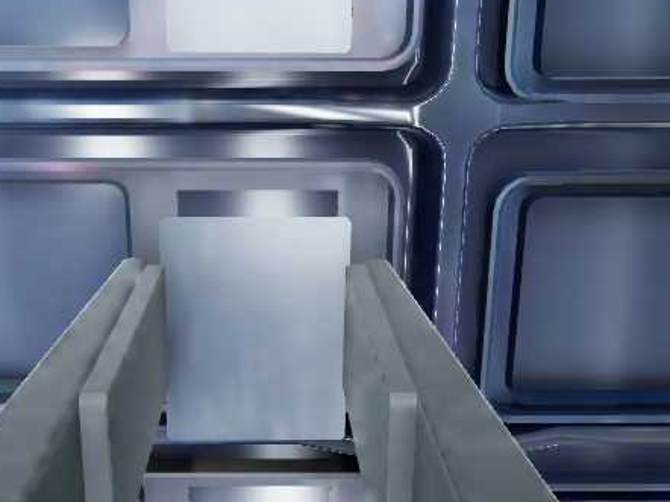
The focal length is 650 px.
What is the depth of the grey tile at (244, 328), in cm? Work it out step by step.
True size ≈ 3.0 cm
Edges: (167, 328), (343, 328)
Apparent size = 343 − 167 = 176 px
Depth = focal length × true size / apparent size = 650 × 3.0 / 176 = 11.1 cm
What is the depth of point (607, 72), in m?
0.116
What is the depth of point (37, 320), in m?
0.127
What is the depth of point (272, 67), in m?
0.110
